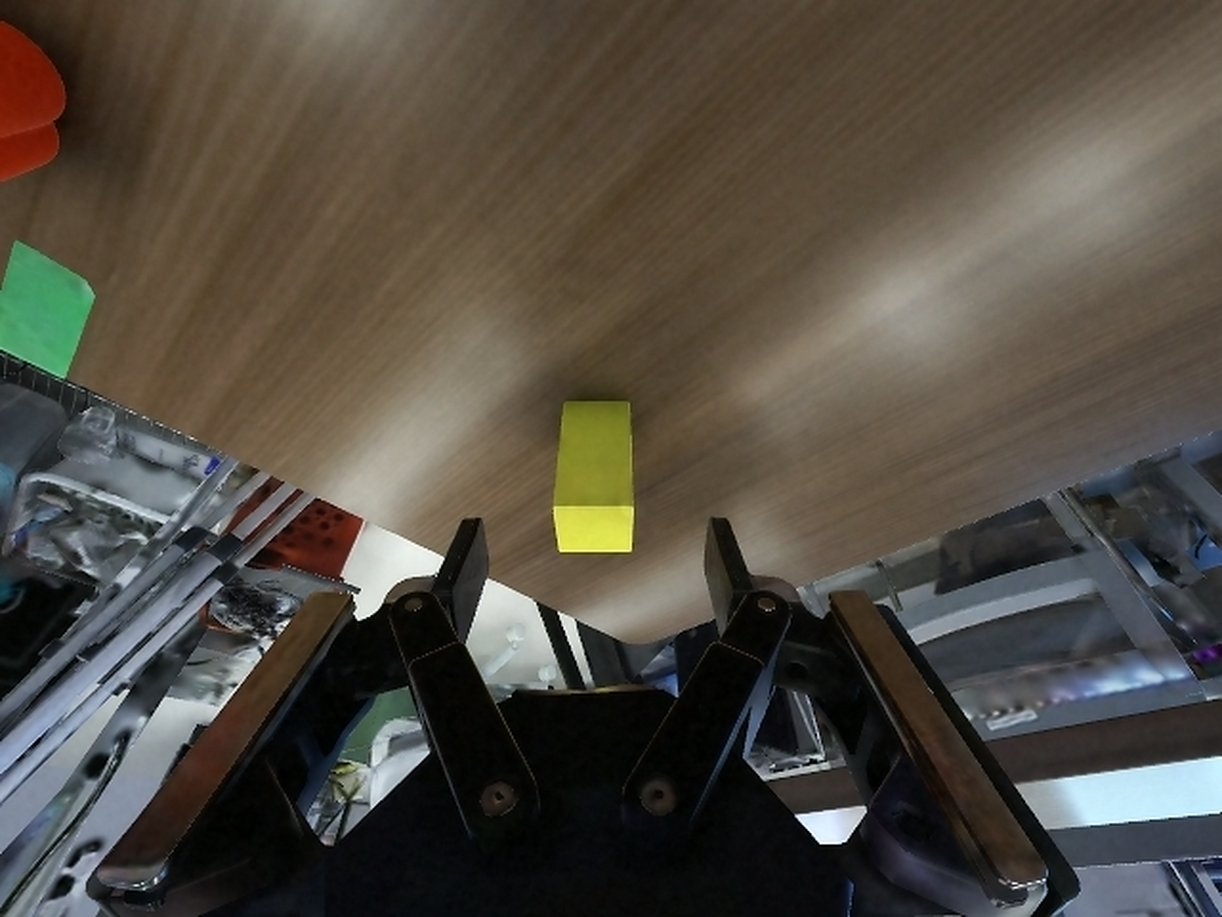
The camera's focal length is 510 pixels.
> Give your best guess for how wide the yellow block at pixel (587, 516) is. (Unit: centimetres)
About 2.9 centimetres.
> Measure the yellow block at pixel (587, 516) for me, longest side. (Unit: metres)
About 0.065 metres.
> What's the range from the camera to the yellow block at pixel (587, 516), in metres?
About 0.186 metres.
